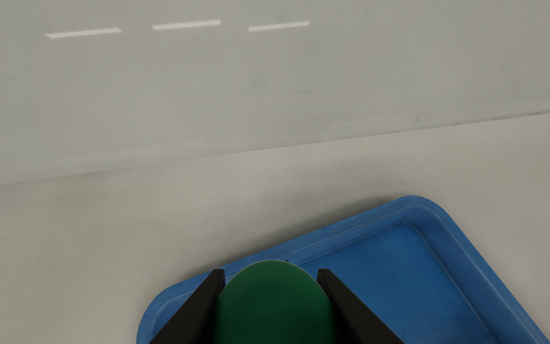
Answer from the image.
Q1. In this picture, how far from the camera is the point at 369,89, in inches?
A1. 11.5 inches or so.

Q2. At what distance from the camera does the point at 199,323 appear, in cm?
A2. Approximately 5.6 centimetres.

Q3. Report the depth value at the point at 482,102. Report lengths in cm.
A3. Close to 34.6 centimetres.

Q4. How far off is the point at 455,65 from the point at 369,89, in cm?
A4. Straight line: 12.4 centimetres.

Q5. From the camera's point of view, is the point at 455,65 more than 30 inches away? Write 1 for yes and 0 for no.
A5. 0

